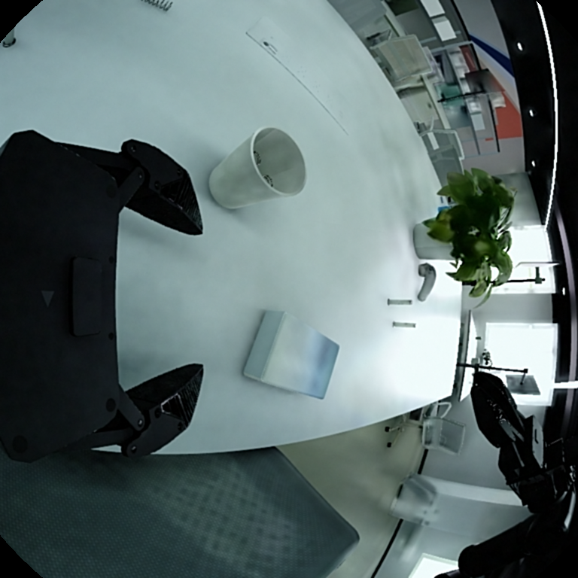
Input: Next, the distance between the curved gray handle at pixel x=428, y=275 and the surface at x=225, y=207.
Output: Approx. 68.7 centimeters
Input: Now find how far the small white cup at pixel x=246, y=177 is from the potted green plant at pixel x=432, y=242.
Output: Approx. 66.4 centimeters
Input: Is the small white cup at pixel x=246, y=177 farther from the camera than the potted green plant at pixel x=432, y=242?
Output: No
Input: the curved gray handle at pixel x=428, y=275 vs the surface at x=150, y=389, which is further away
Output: The curved gray handle at pixel x=428, y=275
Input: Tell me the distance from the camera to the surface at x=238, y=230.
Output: Approx. 27.5 centimeters
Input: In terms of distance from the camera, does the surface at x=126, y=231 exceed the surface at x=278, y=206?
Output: No
